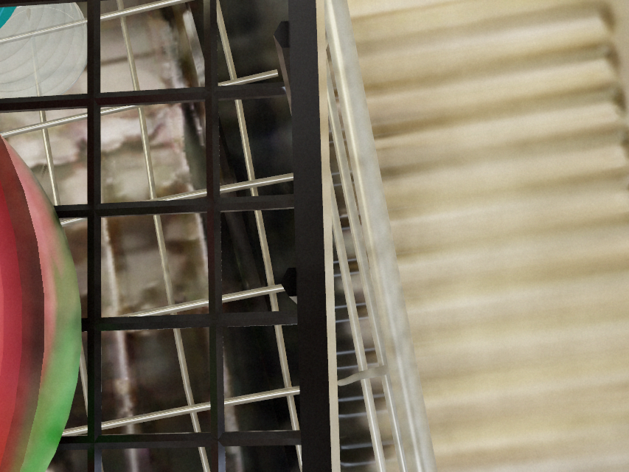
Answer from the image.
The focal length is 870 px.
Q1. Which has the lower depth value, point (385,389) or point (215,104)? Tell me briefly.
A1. Point (215,104) is closer.

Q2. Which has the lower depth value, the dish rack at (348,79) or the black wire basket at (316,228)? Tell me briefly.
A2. The black wire basket is closer.

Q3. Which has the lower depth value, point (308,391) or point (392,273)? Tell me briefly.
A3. Point (308,391) is closer.

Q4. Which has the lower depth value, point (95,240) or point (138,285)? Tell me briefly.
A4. Point (95,240) is closer.

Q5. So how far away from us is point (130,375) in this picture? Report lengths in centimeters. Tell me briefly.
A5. It's about 43.3 cm away.

